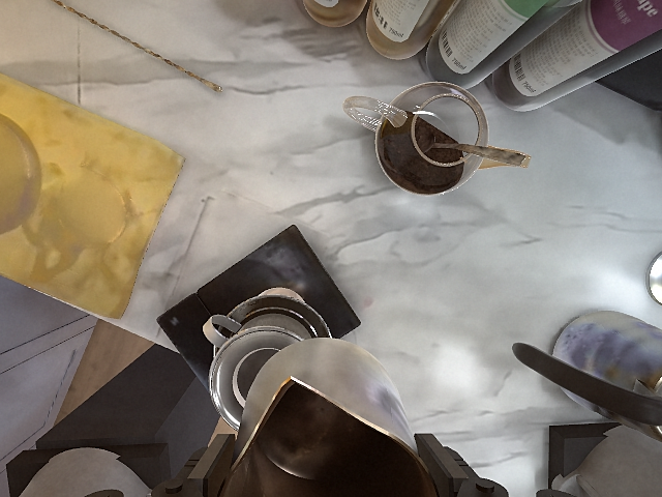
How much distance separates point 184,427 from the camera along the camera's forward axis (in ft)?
1.584

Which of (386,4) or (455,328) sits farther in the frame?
(455,328)

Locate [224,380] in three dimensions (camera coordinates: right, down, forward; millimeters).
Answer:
(-70, 86, 218)

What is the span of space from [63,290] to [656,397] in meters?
0.556

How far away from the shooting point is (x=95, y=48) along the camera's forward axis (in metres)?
0.348

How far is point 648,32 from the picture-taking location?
231 mm

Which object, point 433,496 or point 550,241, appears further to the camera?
point 550,241

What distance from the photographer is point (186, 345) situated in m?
0.360

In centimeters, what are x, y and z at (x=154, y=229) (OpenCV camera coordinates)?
(-19.6, -2.1, 36.7)

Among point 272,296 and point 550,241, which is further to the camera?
point 550,241

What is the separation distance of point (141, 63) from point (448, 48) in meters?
0.311

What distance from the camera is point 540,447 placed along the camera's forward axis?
1.390ft

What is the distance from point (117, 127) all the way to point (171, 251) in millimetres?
143

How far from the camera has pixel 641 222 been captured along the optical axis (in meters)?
0.408

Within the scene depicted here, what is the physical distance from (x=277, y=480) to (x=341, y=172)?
294 mm

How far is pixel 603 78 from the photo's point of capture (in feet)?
1.222

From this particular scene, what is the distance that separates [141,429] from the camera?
40.3 centimetres
